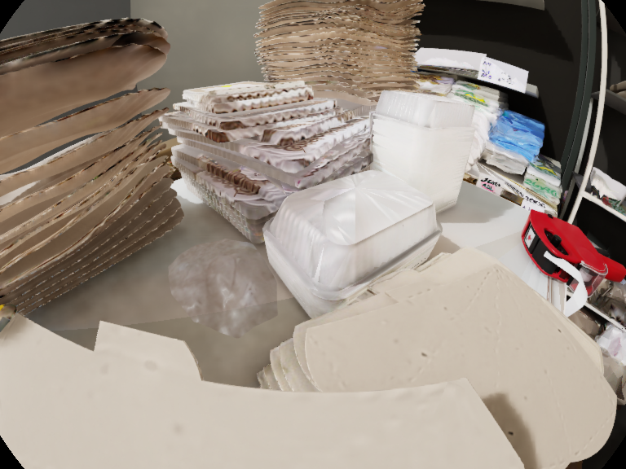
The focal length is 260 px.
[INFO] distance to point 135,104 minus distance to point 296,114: -5.0 inches
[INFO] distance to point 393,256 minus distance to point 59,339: 6.7 inches
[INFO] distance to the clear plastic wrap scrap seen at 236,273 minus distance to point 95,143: 4.0 inches
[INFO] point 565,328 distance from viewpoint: 5.6 inches
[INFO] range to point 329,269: 7.8 inches
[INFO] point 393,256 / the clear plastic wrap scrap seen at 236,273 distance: 6.3 inches
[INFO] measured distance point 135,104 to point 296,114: 7.7 inches
